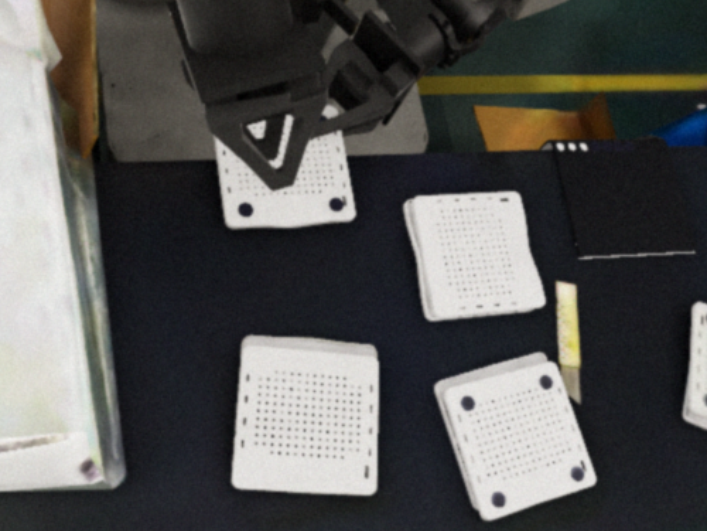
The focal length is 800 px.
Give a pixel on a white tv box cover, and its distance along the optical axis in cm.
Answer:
(246,463), 55.9 cm

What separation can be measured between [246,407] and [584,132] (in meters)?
0.913

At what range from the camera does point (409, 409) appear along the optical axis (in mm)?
619

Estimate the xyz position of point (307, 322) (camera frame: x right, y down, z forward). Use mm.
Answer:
(-35, 43, 617)

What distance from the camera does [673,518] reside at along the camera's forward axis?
0.657m

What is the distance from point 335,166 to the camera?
2.134 feet

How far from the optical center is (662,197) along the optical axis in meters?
0.758

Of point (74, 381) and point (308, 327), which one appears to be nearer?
point (74, 381)

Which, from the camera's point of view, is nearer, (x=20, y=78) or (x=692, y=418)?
(x=20, y=78)

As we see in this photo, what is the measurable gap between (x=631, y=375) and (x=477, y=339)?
14.5 cm

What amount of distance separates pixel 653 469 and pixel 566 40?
4.368 feet

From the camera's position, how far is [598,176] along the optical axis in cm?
74.3

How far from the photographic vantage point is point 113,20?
1.194 m

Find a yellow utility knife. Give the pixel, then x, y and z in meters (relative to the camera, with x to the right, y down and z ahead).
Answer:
[569,313], at (0.184, 0.041, 0.686)

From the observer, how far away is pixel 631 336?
70.2cm

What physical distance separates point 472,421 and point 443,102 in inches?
44.04

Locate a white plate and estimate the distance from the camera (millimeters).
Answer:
(427, 315), 641 millimeters

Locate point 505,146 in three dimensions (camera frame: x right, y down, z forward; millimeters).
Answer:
(232, -181, 1227)

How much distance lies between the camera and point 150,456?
551 millimetres

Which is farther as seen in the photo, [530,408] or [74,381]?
[530,408]
